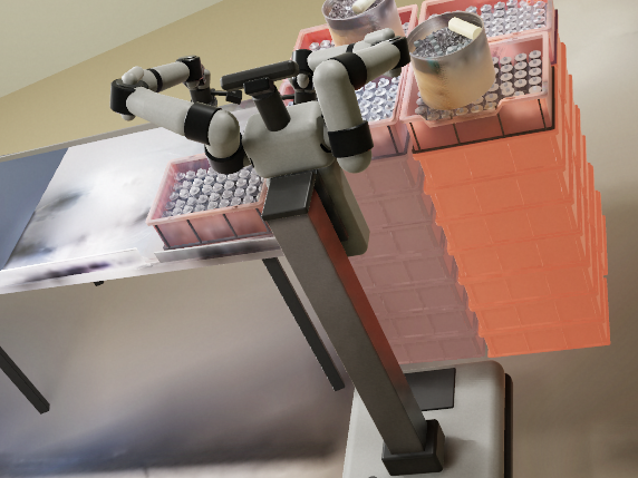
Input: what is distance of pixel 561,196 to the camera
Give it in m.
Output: 2.9m.
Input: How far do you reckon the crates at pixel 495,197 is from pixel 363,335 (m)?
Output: It comes to 0.6m.
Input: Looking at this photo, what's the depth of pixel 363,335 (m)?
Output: Approximately 2.5m.
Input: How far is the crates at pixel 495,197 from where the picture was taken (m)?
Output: 2.9m.
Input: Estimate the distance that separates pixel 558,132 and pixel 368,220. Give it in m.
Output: Best guess: 0.6m.
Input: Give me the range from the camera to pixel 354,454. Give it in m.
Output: I'd say 3.0m.
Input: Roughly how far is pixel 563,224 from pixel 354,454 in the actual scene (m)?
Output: Somewhere around 0.9m.
